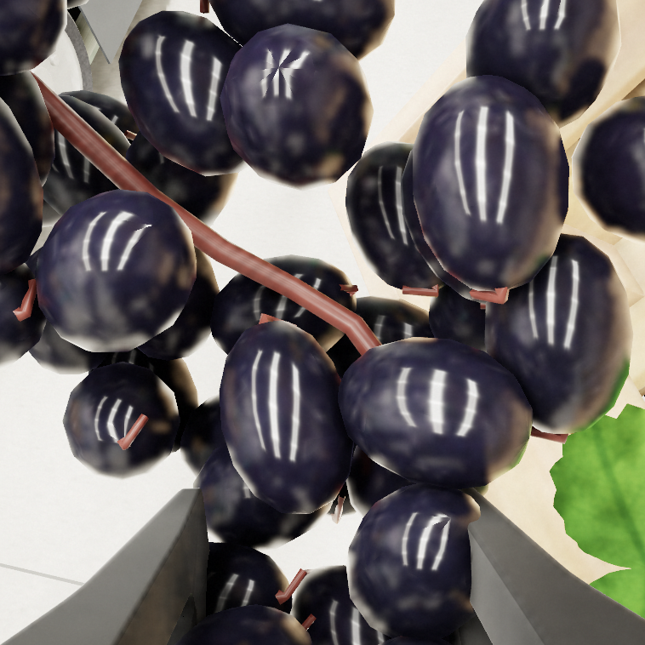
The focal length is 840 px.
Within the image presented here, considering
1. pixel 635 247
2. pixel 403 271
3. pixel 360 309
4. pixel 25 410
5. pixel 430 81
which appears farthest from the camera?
pixel 25 410

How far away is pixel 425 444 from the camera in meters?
0.097

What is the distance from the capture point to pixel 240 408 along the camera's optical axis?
107 millimetres

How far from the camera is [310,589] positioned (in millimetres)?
127

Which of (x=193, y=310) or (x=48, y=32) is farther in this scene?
(x=193, y=310)

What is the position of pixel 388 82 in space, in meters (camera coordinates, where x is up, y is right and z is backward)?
(0.275, 0.075, -0.970)

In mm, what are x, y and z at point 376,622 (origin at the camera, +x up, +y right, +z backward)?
(-37, 7, -103)

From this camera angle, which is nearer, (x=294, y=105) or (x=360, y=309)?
(x=294, y=105)

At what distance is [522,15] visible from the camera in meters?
0.096

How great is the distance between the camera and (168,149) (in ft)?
0.374

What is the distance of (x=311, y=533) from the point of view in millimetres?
707

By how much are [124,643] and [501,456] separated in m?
0.047

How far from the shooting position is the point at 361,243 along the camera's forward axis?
132 mm

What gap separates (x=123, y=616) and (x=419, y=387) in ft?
0.137

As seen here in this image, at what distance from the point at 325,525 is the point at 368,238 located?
1.995 ft

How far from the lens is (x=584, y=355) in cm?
9.9

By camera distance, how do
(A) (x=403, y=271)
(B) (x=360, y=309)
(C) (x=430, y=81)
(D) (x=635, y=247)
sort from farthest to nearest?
(D) (x=635, y=247) > (C) (x=430, y=81) > (B) (x=360, y=309) > (A) (x=403, y=271)

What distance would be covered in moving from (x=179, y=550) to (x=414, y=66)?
3.094 ft

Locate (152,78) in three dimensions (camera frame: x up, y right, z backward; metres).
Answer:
(0.032, -0.022, -0.110)

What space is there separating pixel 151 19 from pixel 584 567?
17.5 cm

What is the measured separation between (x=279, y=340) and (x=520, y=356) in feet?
0.101

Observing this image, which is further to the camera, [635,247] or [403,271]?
[635,247]

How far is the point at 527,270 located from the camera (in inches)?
3.72
